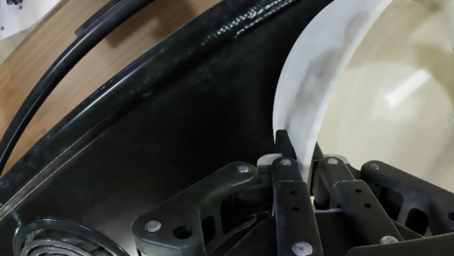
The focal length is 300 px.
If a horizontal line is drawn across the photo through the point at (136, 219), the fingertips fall above it.
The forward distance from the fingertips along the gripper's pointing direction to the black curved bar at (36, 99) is 5in.
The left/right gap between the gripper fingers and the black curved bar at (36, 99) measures 11in to the left.
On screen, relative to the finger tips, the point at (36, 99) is higher.
